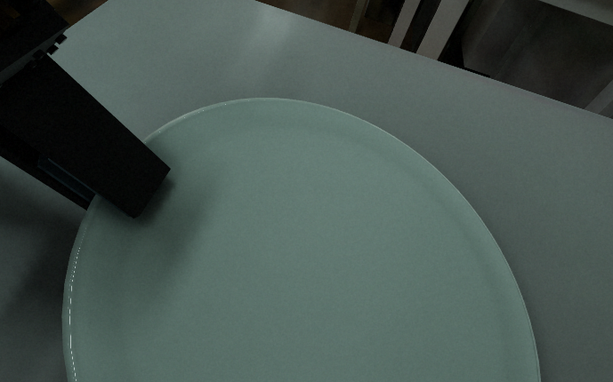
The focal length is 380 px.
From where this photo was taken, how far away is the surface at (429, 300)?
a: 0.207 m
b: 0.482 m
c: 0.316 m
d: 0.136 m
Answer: a
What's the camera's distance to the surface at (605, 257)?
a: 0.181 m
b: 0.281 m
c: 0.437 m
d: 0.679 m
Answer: b
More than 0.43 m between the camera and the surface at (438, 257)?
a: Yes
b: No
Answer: b
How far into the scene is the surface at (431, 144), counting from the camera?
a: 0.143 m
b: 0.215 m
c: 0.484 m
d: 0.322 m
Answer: d
